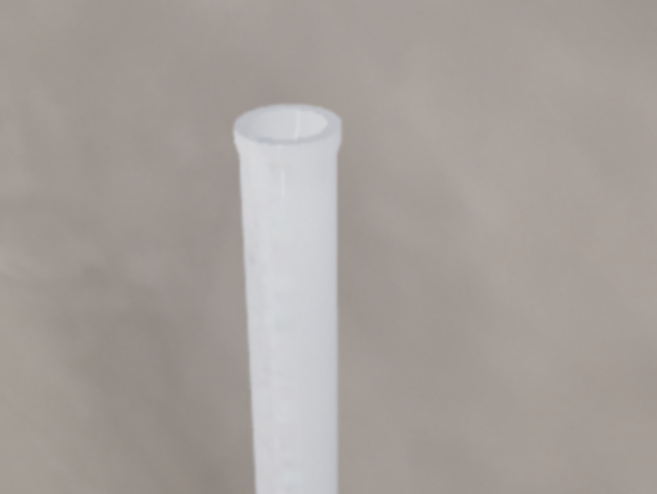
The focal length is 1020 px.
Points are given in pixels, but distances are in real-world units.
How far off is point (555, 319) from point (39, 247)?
0.116 m

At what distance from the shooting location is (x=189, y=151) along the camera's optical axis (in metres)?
0.187

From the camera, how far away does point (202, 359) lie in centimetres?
20.4

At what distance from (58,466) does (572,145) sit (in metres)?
0.155

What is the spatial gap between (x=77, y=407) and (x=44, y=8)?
9.2cm

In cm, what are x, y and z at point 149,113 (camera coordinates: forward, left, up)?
(18.9, 3.4, 2.5)

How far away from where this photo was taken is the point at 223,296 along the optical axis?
0.639 ft

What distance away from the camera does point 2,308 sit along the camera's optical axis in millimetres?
235

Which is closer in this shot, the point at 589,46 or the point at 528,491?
the point at 589,46

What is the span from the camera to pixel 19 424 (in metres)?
0.247

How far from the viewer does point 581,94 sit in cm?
14.4

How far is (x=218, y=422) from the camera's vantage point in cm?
20.8

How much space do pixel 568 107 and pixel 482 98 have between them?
13 mm

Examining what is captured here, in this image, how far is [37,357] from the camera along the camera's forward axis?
23.4cm

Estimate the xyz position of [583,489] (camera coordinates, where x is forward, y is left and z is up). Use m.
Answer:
(0.167, -0.040, -0.038)

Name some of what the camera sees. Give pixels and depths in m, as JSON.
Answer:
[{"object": "tube", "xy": [284, 185], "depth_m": 0.067}]

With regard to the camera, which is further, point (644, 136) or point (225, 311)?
point (225, 311)

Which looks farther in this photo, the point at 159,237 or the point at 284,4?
the point at 159,237
